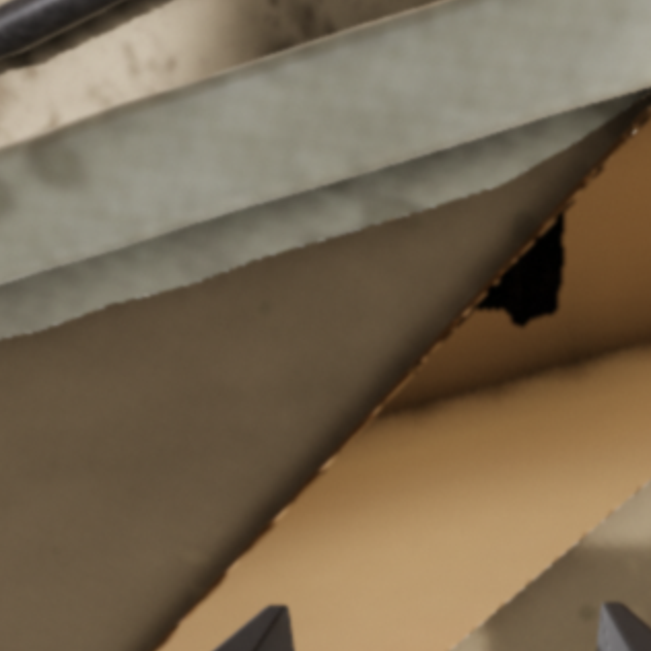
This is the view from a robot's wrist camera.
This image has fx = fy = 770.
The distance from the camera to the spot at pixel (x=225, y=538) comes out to 7.9 inches.
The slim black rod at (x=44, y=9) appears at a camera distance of 8.6 inches.
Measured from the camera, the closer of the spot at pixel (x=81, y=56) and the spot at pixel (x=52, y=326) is the spot at pixel (x=52, y=326).
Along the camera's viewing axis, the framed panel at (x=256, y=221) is 6.5 inches out.
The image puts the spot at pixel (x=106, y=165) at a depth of 5.8 inches.
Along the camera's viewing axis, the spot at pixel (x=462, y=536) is 7.2 inches out.
